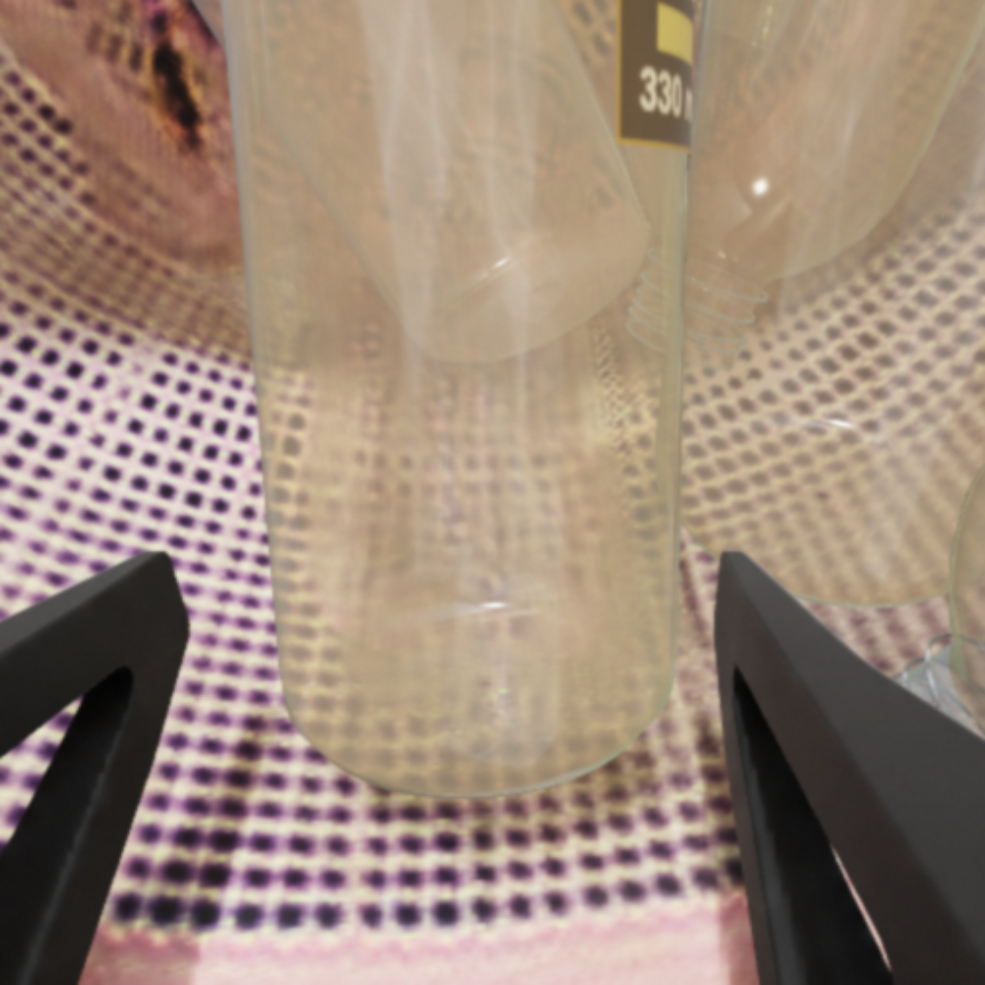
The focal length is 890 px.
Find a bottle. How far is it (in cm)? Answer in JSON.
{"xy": [499, 454], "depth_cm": 10.5}
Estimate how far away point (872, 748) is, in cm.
6.6
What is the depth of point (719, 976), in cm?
13.0
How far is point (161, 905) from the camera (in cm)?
12.9
